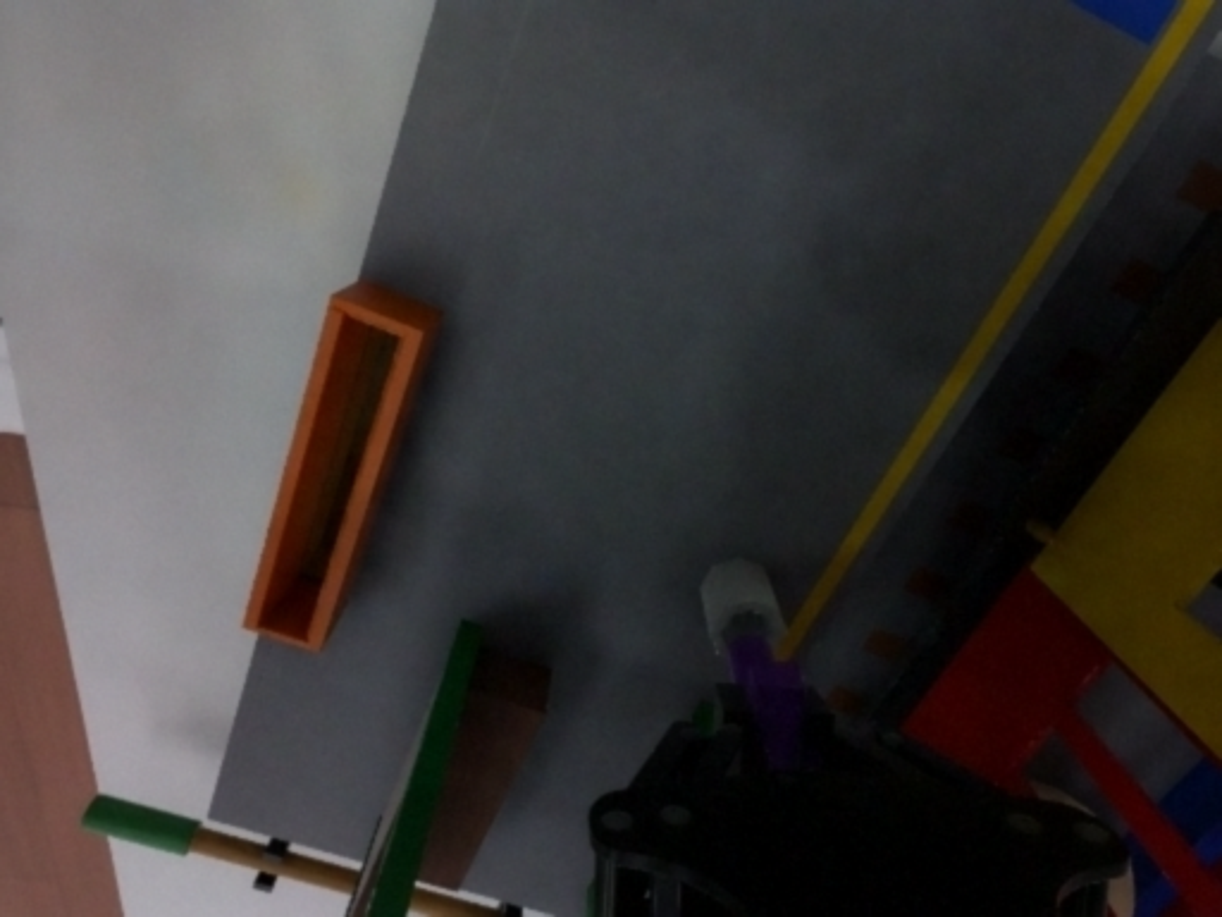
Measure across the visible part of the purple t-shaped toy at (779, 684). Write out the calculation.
True size ≈ 1.4 cm
Opposite edges: (747, 698), (801, 676)
Apparent size = sqrt((801 - 747)^2 + (698 - 676)^2) = 58 px
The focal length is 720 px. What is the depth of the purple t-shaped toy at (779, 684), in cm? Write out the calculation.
Depth = focal length * true size / apparent size = 720 * 1.4 / 58 = 17.4 cm
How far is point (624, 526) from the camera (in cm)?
23.0
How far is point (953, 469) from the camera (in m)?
0.266
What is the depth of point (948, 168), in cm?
18.8
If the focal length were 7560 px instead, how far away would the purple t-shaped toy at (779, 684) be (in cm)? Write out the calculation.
Depth = focal length * true size / apparent size = 7560 * 1.4 / 58 = 182.5 cm
